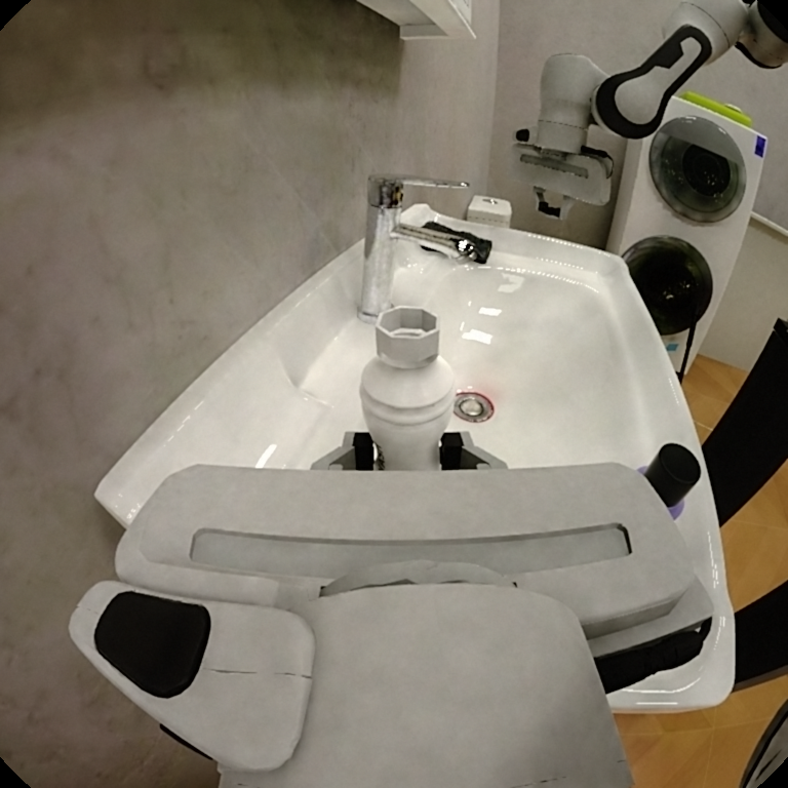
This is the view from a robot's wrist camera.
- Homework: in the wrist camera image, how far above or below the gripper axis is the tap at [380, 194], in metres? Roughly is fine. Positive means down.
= -0.16
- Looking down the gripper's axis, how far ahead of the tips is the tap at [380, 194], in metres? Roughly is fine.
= 0.27
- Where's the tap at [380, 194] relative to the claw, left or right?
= left
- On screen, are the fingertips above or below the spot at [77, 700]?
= above
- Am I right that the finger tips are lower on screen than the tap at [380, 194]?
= yes
